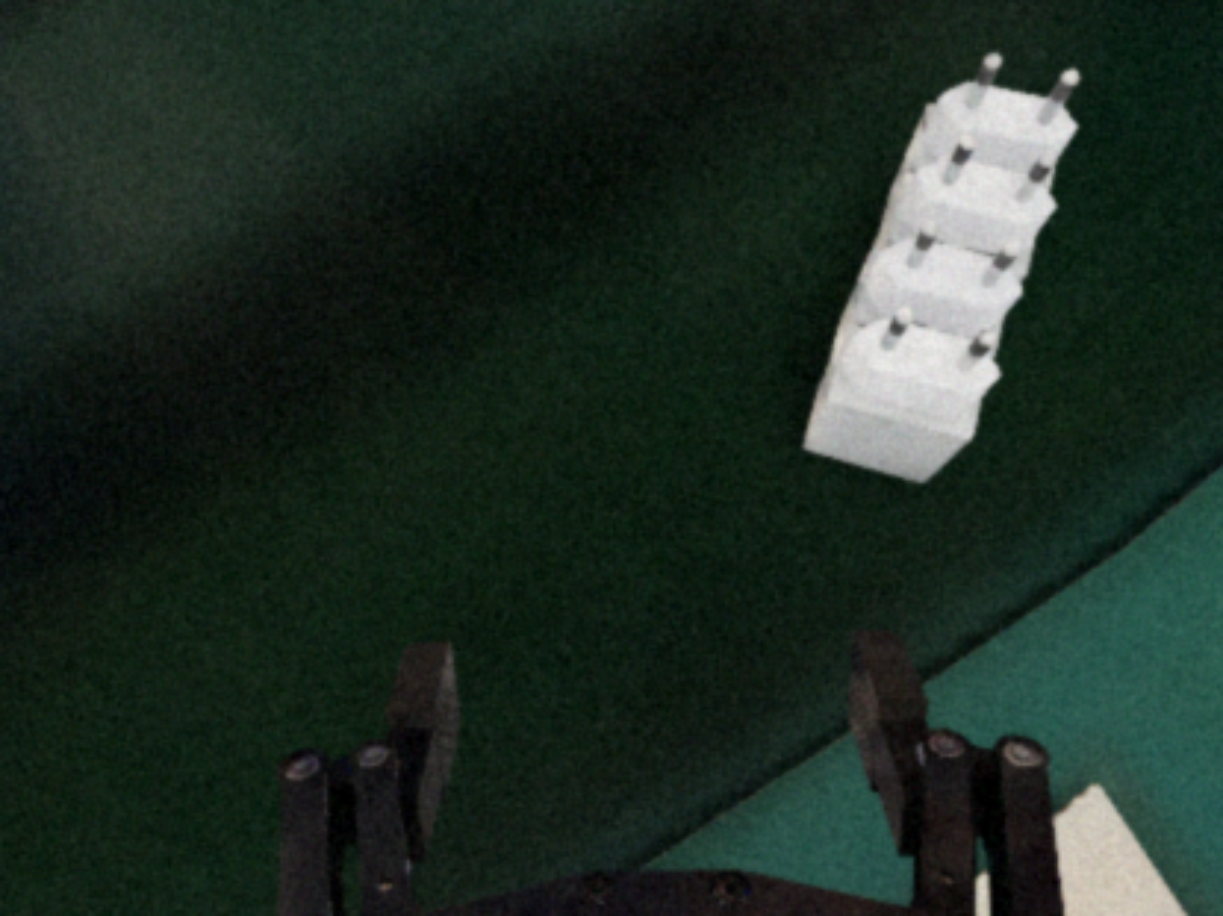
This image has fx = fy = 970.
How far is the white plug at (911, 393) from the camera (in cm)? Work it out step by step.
Physical size ~ 4.2 cm
Edge pixels: (825, 369), (978, 413)
Size in pixels = sqrt((978 - 825)**2 + (413 - 369)**2) = 159 px
Distance = focal length * physical size / size in pixels = 970 * 4.2 / 159 = 25.6 cm
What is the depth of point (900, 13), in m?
0.34
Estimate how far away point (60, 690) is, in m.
0.29
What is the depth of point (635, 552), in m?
0.29
